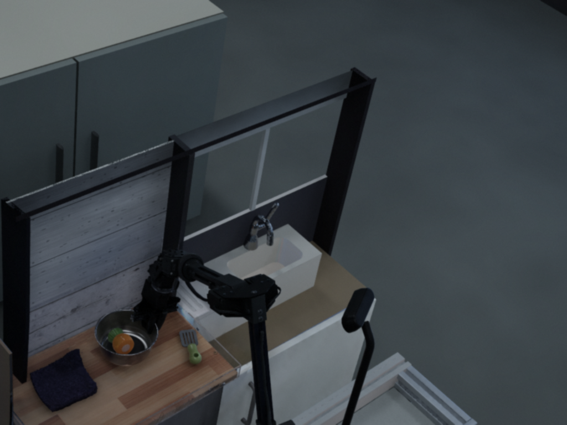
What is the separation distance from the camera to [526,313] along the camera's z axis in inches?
117.73

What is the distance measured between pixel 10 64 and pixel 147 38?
1.118ft

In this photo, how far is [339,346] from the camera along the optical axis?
91.10 inches

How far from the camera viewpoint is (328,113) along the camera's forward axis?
11.818 feet

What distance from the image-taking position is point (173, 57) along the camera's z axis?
2.55 meters

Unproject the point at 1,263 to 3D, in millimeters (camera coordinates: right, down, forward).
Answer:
(-697, 125, 2566)

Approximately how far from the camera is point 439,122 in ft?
12.04

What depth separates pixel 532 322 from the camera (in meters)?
2.97

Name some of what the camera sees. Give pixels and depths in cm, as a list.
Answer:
- purple cloth (53, 387): 185.6 cm
- orange vegetable (114, 336): 190.6 cm
- spatula (191, 350): 197.0 cm

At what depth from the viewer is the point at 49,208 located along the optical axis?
1648 mm

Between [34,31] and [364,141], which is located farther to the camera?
[364,141]

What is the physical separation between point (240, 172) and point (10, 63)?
110.3 cm

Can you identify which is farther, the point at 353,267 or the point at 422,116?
the point at 422,116

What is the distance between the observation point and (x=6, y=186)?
242.4cm

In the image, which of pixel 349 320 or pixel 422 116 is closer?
pixel 349 320

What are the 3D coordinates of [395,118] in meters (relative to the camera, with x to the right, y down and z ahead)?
(0.393, -0.331, 3.644)

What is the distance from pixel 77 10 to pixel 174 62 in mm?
261

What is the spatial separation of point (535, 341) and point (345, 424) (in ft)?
4.23
